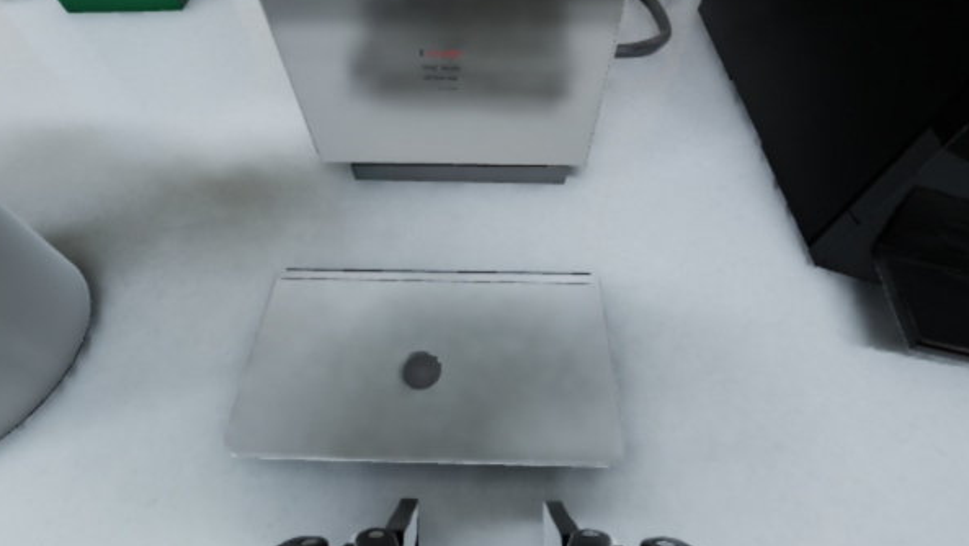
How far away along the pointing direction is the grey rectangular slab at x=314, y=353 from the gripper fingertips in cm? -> 3.5 centimeters
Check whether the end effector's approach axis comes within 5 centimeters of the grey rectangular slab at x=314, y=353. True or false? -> False
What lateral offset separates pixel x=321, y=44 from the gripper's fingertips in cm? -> Left by 8.4 centimeters
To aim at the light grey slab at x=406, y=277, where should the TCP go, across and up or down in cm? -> Left by 4.1 centimeters, up by 10.6 centimeters
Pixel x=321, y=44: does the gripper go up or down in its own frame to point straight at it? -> Up
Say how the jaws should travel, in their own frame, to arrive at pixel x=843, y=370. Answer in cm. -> Right by 19.4 centimeters, up by 5.6 centimeters, forward by 5.7 centimeters
